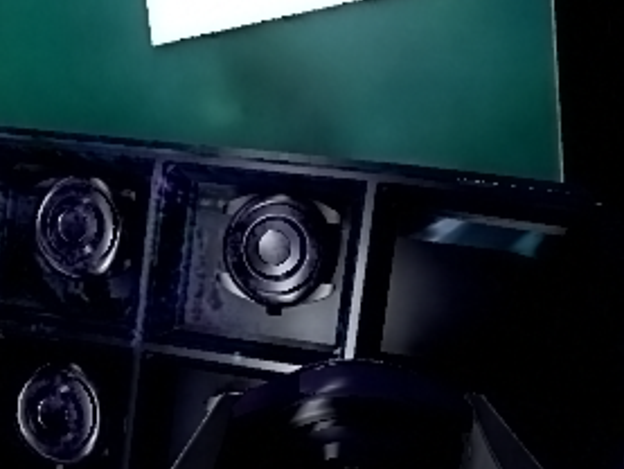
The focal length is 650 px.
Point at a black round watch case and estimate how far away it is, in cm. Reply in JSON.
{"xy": [86, 208], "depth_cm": 22.4}
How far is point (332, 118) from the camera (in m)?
0.401
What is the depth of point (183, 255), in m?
0.230
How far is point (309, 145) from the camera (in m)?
0.405
